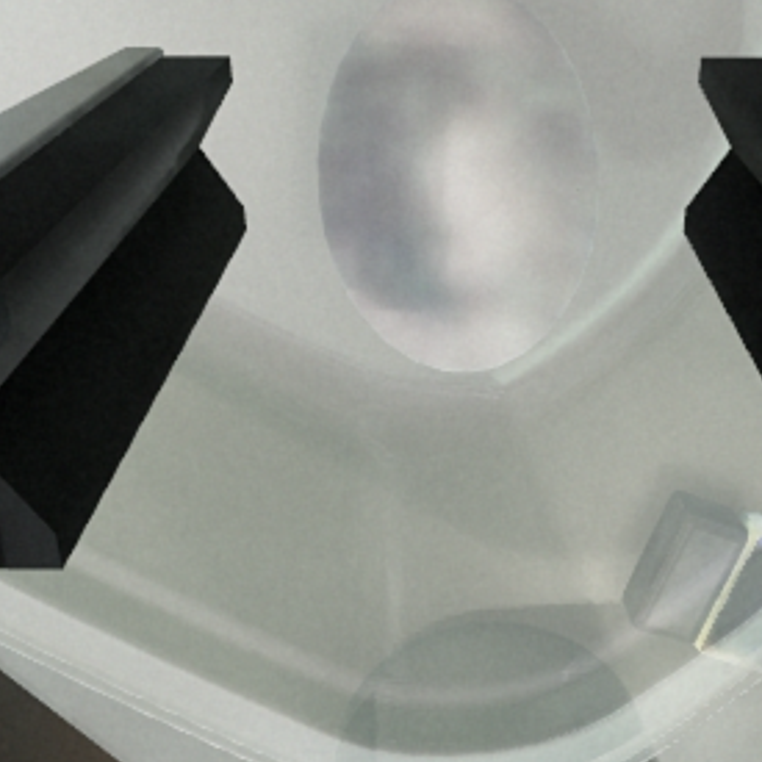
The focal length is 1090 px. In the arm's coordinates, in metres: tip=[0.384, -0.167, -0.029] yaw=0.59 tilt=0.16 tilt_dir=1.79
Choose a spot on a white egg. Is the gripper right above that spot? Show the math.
White egg: at (450, 261)
Going straight down, the gripper lands at: (458, 128)
Offset right in the image ~ -0.001 m
Offset up in the image ~ -0.017 m
Image right, in the arm's axes = (cos(yaw), sin(yaw)) = (cos(0.59), sin(0.59)) = (0.831, 0.556)
Image up, in the arm's axes = (-sin(yaw), cos(yaw)) = (-0.556, 0.831)
Move = offset right * image right + offset up * image up = -0.001 * (0.831, 0.556) + (-0.017) * (-0.556, 0.831) = (0.009, -0.015) m
Target = tip + move = (0.384, -0.167) + (0.009, -0.015) = (0.393, -0.182) m
Length of the move = sqrt(0.009**2 + (-0.015)**2) = 0.017 m
Lined up (within 0.02 m)? 0.017 < 0.02, so yes
